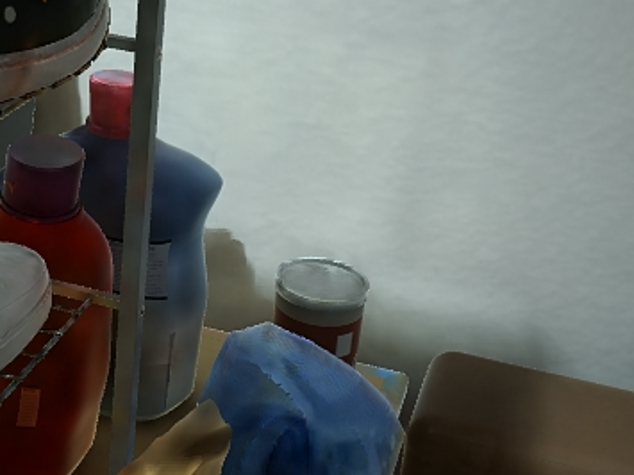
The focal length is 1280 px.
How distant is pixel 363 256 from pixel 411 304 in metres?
0.068

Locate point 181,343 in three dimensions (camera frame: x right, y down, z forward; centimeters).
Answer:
(-12.3, 9.6, 115.0)

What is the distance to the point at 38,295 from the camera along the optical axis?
0.842 m

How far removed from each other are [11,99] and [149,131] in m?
0.160

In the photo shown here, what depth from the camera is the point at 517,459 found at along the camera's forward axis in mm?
1091

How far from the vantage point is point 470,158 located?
120.7 centimetres

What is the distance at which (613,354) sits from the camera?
1252 millimetres

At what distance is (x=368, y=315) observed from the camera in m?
1.299

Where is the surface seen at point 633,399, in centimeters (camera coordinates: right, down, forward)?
(28.1, 14.5, 118.0)

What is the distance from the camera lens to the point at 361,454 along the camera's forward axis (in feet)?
3.366

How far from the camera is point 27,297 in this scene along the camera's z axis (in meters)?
0.829

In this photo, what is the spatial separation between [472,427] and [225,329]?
1.106ft

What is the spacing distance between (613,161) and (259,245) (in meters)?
0.352

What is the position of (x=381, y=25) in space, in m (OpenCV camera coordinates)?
(0.058, -0.193, 1.176)

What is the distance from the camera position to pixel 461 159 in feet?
3.968

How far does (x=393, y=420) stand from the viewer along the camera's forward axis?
107.3cm

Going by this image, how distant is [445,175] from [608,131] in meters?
0.151
